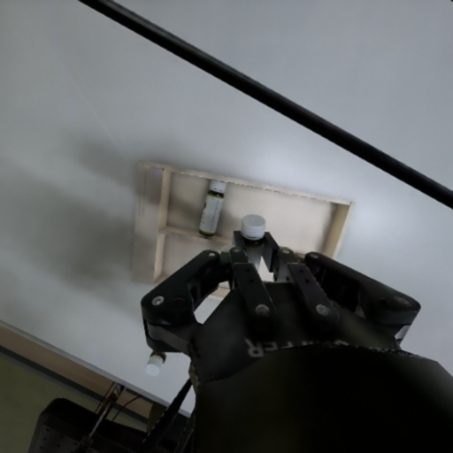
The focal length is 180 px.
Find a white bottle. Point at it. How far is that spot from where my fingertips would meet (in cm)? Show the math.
Where the fingertips would meet: pixel (250, 240), depth ≈ 17.4 cm
White bottle: pixel (213, 200), depth ≈ 23.7 cm
Forward = object depth - fingertip depth = 23.7 - 17.4 = 6.3 cm
Right of the fingertips ≈ -4.1 cm
Down from the fingertips ≈ -4.9 cm
Distance = √(forward² + right² + down²) = √(6.3² + (-4.1)² + (-4.9)²) = 9.0 cm
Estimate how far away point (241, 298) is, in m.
0.086
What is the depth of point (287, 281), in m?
0.101
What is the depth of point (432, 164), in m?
0.228
